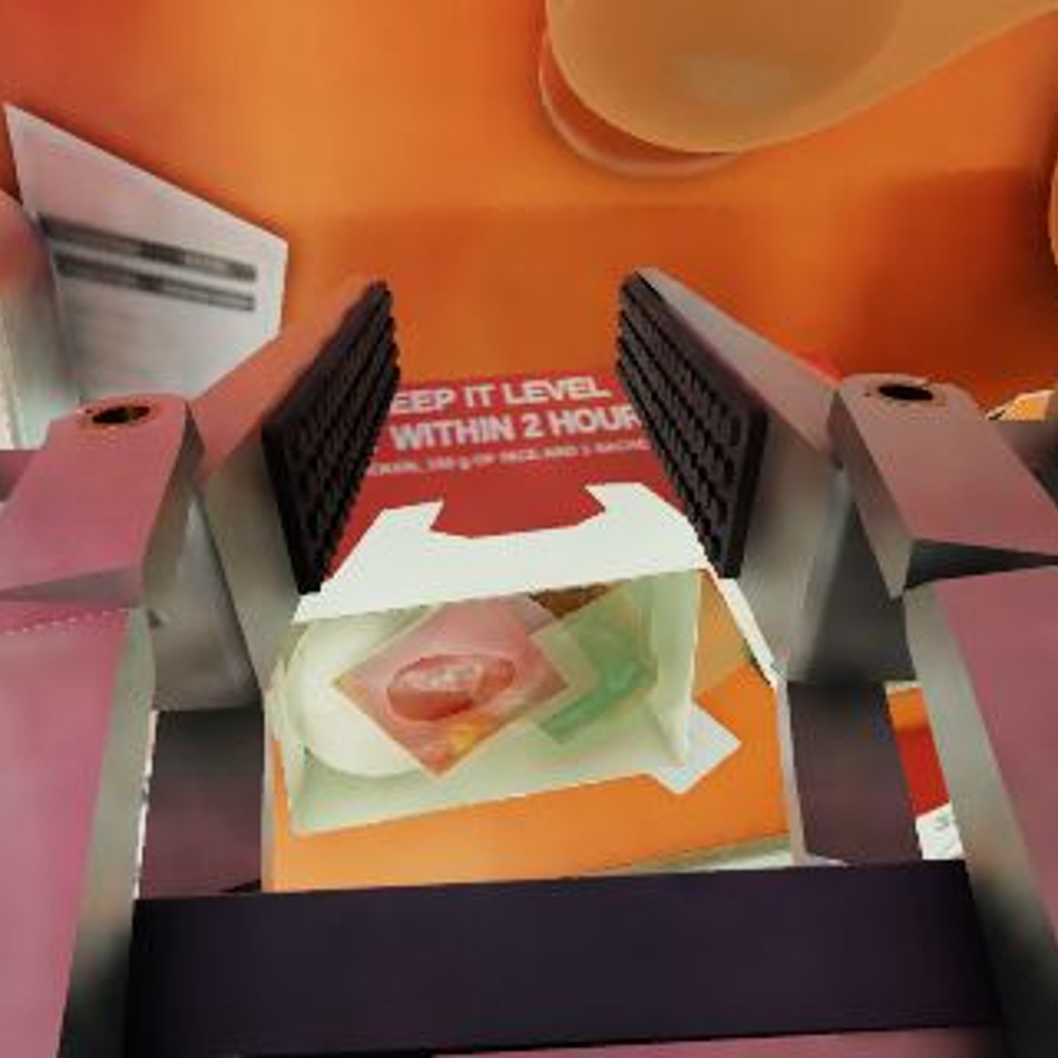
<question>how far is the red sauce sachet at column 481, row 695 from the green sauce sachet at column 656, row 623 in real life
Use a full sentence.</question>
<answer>The estimated distance from the red sauce sachet at column 481, row 695 to the green sauce sachet at column 656, row 623 is 7.8 cm.</answer>
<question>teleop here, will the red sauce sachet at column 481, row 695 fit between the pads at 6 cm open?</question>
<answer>No</answer>
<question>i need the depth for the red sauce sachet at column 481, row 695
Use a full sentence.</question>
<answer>The red sauce sachet at column 481, row 695 is at a depth of 27.1 cm.</answer>
